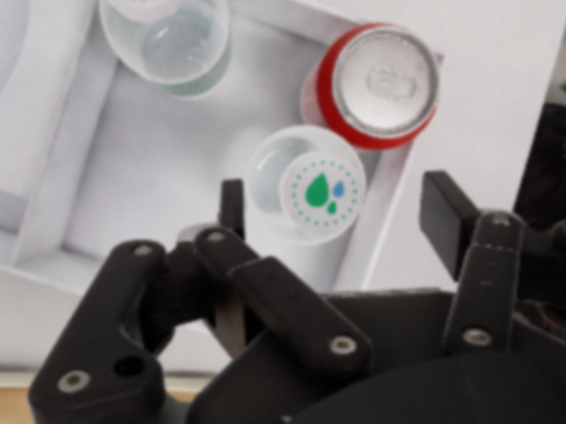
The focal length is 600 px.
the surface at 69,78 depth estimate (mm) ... 332
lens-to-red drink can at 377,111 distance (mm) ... 303
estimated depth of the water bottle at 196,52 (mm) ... 274
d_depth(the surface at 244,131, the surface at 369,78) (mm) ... 110
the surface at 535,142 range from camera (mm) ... 818
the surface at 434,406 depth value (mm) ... 71
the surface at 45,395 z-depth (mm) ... 106
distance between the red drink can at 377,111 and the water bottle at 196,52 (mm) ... 94
